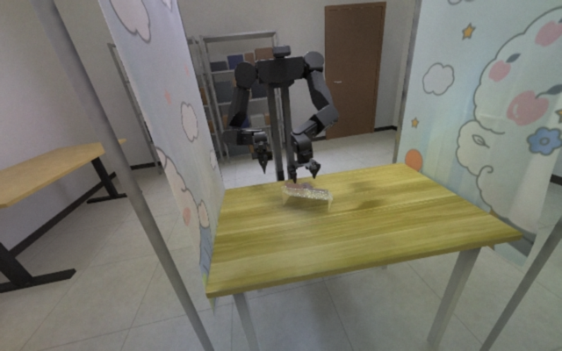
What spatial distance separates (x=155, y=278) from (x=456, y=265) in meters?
1.800

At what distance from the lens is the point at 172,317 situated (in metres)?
1.263

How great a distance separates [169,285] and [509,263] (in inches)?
89.88

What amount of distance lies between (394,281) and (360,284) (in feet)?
0.718

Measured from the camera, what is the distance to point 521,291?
722 millimetres

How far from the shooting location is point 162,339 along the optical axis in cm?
115.9

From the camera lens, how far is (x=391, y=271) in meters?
1.389

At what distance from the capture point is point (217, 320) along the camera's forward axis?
1.218m

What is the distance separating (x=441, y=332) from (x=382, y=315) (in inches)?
10.82

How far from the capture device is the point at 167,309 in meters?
1.311

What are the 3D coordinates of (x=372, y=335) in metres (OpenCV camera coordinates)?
(0.474, 0.827, 1.073)

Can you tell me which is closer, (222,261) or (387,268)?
(222,261)

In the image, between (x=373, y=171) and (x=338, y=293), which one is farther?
(x=338, y=293)

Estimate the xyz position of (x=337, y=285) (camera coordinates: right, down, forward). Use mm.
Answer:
(364, 709, 1338)

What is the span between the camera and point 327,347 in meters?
1.048

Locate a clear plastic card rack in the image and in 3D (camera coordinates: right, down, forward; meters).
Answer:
(314, 193), at (0.134, 0.071, 0.822)

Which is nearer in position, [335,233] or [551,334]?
[335,233]

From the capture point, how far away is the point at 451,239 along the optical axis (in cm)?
64.7
